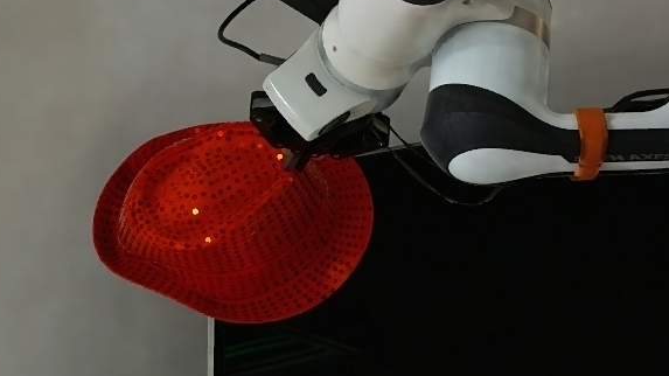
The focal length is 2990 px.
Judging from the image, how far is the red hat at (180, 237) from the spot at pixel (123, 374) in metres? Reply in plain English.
The vector from the red hat at (180, 237) to the spot at pixel (123, 374) has a length of 0.3 metres.

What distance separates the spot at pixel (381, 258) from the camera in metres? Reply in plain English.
The distance between the lens and the spot at pixel (381, 258) is 2.9 metres.

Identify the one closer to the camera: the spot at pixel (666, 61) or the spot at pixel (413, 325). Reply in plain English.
Of the spot at pixel (666, 61) and the spot at pixel (413, 325), the camera is closer to the spot at pixel (413, 325).

